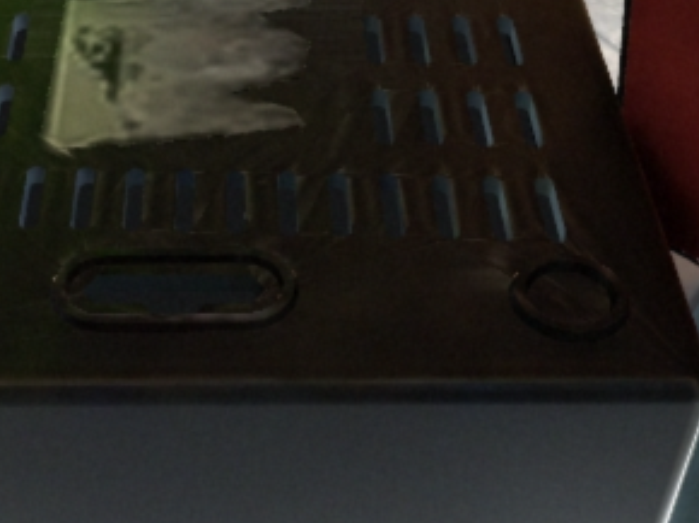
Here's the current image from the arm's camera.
Seen from the camera, the black electronic box at x=251, y=109 lies at a depth of 152 mm.
The spot at pixel x=642, y=39 has a depth from the camera of 150 mm.
The spot at pixel x=415, y=447 appears at a camera distance of 129 mm.
